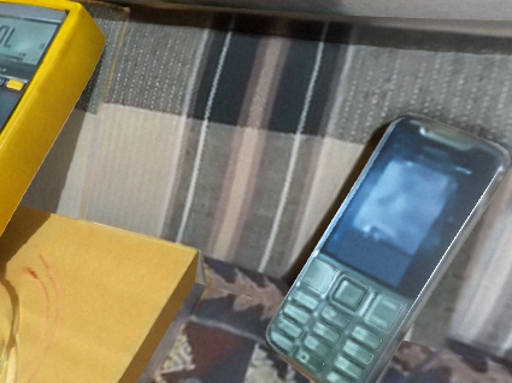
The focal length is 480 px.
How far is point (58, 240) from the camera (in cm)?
27.9
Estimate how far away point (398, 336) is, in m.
0.188
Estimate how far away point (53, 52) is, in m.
0.250
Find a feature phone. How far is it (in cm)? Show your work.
Pixel: (405, 229)
Endpoints: (305, 376), (461, 130)
Size in the image = √((461 − 305)² + (376 − 130)²) = 291 px
Physical size ≈ 12.0 cm
Depth = focal length × physical size ÷ size in the image = 480 × 12.0 ÷ 291 = 19.8 cm
